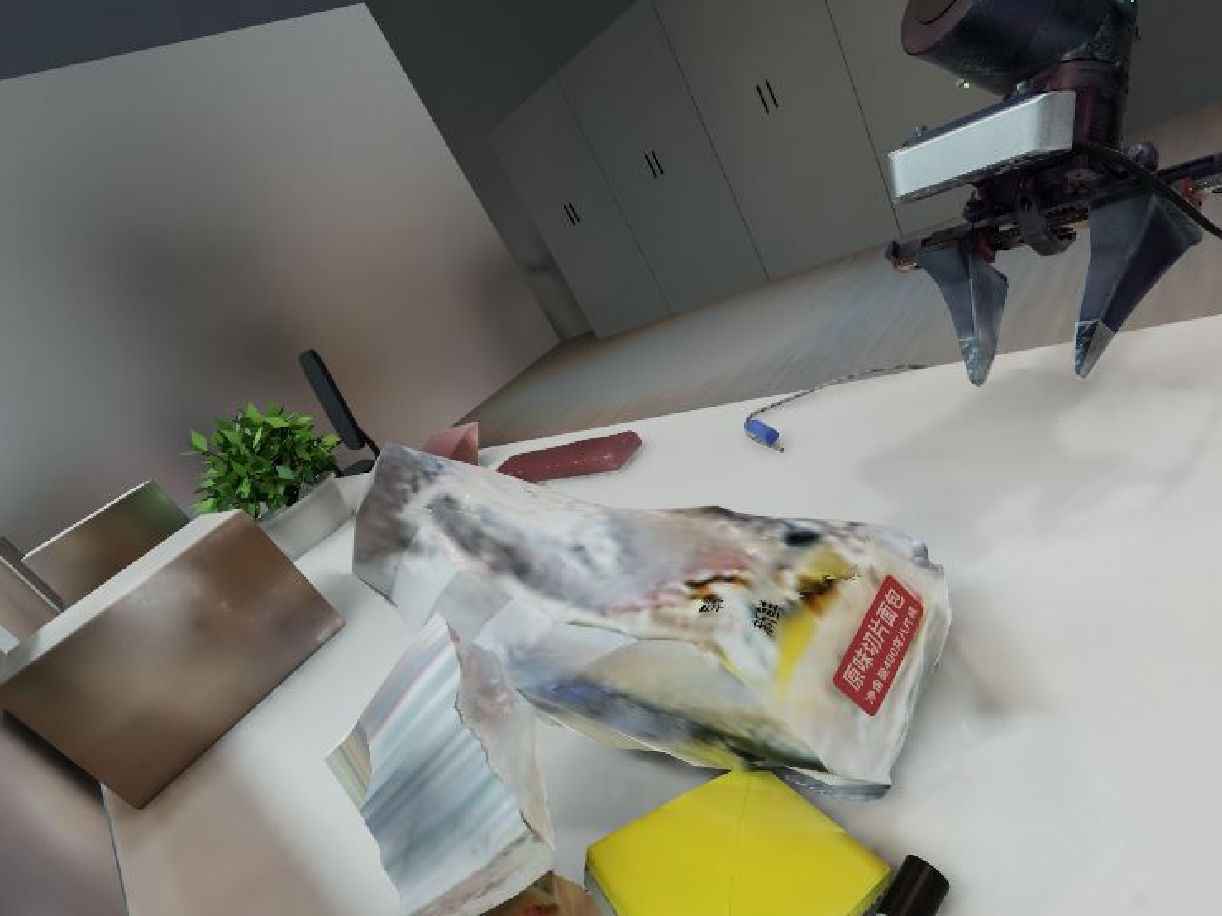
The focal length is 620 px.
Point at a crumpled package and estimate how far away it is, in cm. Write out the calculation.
Pixel: (440, 731)
Edges: (383, 681), (519, 890)
Span in pixels = √((519 − 383)² + (890 − 681)²) = 249 px
Actual span ≈ 9.2 cm
Distance = focal length × actual span ÷ span in pixels = 620 × 9.2 ÷ 249 = 22.9 cm
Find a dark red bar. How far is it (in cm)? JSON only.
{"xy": [599, 452], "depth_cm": 76.2}
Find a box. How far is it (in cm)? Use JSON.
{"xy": [172, 672], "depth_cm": 65.4}
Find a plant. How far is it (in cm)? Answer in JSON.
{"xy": [245, 480], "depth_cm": 111.7}
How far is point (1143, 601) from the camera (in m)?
0.294
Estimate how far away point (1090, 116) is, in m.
0.312
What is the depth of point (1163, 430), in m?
0.376
